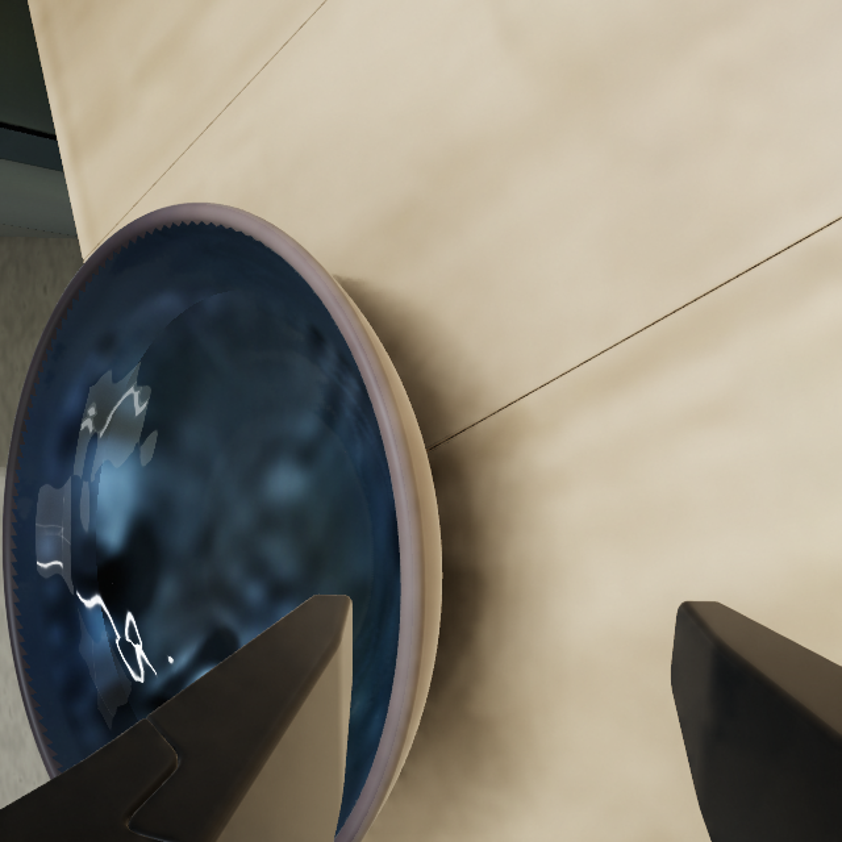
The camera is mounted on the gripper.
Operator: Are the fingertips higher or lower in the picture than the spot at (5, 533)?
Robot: In the picture, the fingertips appear lower than the spot at (5, 533).
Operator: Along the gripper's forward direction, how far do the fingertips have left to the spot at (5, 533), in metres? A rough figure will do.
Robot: About 0.23 metres.
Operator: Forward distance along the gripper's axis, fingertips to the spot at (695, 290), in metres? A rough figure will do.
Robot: The spot at (695, 290) is 0.13 metres ahead.
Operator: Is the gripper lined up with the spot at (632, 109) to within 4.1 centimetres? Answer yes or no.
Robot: No
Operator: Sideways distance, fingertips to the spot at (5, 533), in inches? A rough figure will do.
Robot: Best guess: 6 inches to the left.
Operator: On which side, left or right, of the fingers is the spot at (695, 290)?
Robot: The spot at (695, 290)? right.
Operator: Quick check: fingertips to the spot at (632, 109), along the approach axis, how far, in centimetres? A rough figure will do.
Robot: Around 16 centimetres forward.
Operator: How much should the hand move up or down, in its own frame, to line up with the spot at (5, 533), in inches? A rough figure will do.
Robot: It's 4 inches down in the gripper's frame.
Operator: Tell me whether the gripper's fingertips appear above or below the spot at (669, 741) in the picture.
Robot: In the picture, the gripper's fingertips are above the spot at (669, 741).
